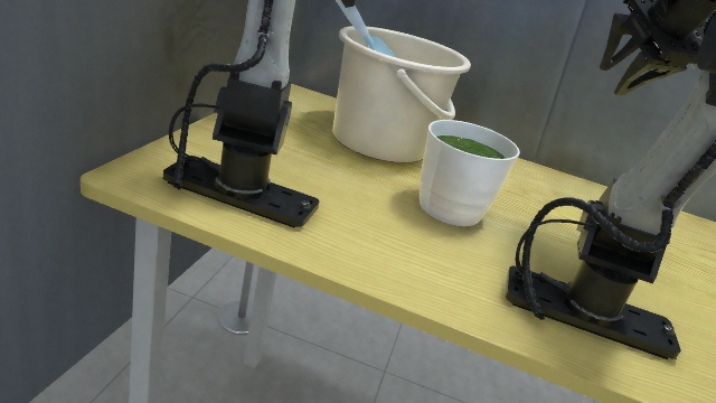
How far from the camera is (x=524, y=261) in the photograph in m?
0.67

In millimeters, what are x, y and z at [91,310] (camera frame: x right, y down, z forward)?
(-402, 164, 842)

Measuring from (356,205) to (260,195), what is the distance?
0.14m

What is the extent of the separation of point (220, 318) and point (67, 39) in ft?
3.57

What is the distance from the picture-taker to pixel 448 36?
3.569 ft

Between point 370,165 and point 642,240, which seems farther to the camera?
point 370,165

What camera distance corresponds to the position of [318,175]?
848 millimetres

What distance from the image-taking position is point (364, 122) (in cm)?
91.9

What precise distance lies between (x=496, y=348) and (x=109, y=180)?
507 mm

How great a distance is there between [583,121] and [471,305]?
57.2 centimetres

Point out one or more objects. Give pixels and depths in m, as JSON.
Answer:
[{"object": "light blue utensil", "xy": [375, 46], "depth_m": 0.984}, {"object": "white container", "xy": [452, 157], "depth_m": 0.743}]

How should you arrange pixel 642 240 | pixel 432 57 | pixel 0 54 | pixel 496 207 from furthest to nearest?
1. pixel 432 57
2. pixel 496 207
3. pixel 642 240
4. pixel 0 54

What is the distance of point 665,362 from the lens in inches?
24.77

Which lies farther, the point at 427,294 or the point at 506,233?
the point at 506,233

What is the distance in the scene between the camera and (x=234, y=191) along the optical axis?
701 millimetres

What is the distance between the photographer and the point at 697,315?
735 mm

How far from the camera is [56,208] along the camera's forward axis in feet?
2.29

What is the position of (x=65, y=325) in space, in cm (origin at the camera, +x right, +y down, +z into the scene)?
(-41.7, 17.6, 79.6)
